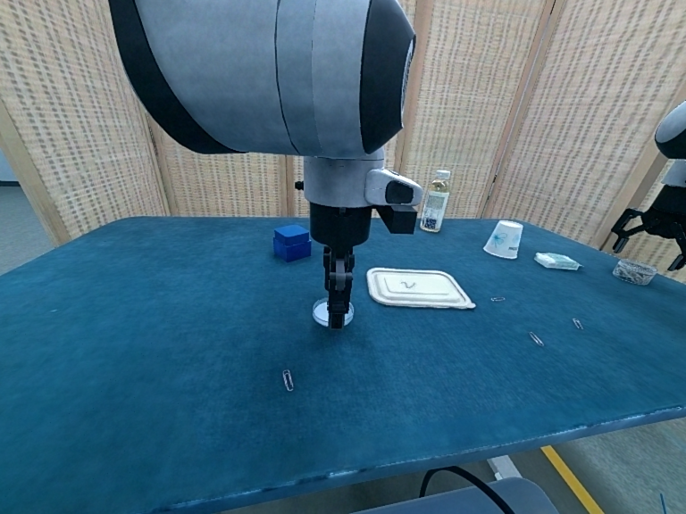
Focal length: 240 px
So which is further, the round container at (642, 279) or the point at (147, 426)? the round container at (642, 279)
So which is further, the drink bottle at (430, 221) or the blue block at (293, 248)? the drink bottle
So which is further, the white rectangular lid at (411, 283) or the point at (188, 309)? the white rectangular lid at (411, 283)
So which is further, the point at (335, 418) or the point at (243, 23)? the point at (335, 418)
